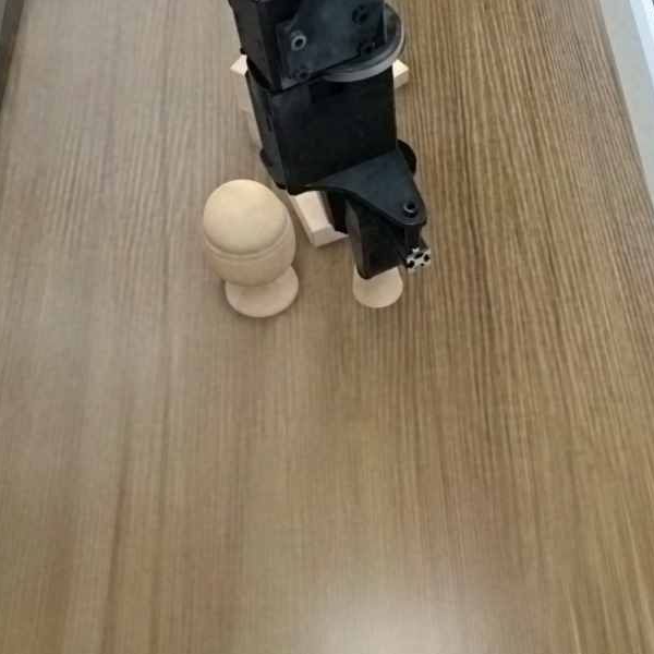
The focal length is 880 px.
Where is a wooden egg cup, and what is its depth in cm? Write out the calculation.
Position in the image: (262, 297)
Endpoints: (214, 270), (295, 252)
Size in pixels = √((295 - 214)² + (270 - 252)²) = 83 px
Real size ≈ 4.4 cm
Depth = focal length × real size / size in pixels = 880 × 4.4 / 83 = 46.7 cm
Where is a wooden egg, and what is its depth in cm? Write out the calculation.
Position in the image: (232, 215)
Endpoints: (203, 216), (284, 216)
Size in pixels = 284 - 203 = 81 px
Real size ≈ 4.1 cm
Depth = focal length × real size / size in pixels = 880 × 4.1 / 81 = 44.5 cm
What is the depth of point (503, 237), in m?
0.530
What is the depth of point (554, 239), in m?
0.529
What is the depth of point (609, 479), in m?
0.453
